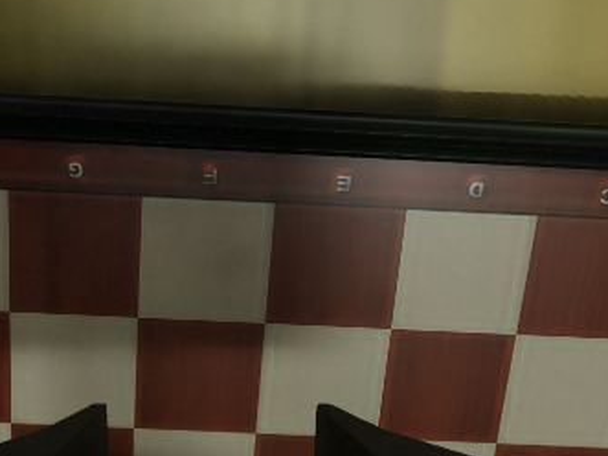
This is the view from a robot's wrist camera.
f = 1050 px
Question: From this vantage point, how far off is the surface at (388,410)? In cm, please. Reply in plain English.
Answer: The surface at (388,410) sits 30.0 cm from the camera.

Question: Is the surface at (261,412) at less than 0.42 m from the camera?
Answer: Yes.

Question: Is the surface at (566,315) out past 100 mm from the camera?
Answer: Yes.

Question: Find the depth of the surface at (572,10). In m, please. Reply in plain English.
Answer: The camera sees the surface at (572,10) at a depth of 0.294 m.

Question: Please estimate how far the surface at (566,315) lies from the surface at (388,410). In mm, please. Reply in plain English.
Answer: The straight-line distance between the surface at (566,315) and the surface at (388,410) is 56 mm.

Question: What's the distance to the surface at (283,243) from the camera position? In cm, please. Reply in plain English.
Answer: Relative to the camera, the surface at (283,243) sits at a depth of 28.1 cm.

